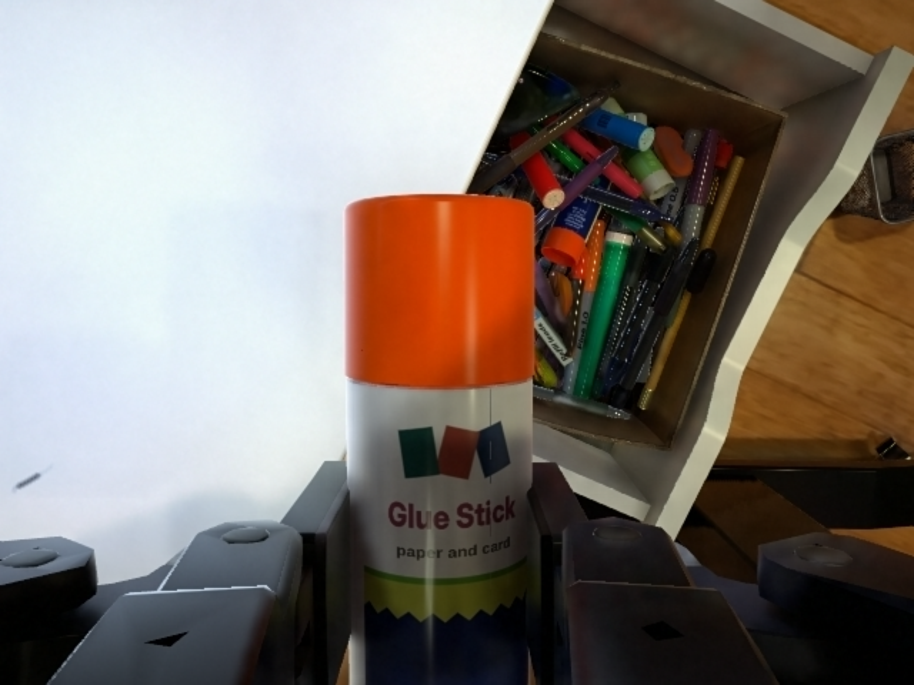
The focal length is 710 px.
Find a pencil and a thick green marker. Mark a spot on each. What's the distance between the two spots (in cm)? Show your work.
Pencil: at (649, 387), depth ≈ 50.0 cm
Thick green marker: at (594, 334), depth ≈ 50.8 cm
Gap across the image ≈ 5.2 cm
Depth gap = 50.8 - 50.0 = 0.8 cm
Straight-line distance = √(gap across the image² + depth gap²) = √(5.2² + 0.8²) = 5.3 cm
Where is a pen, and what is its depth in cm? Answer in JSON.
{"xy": [574, 403], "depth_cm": 48.5}
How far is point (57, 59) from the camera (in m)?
0.154
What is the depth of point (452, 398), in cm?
9.2
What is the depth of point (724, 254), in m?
0.471
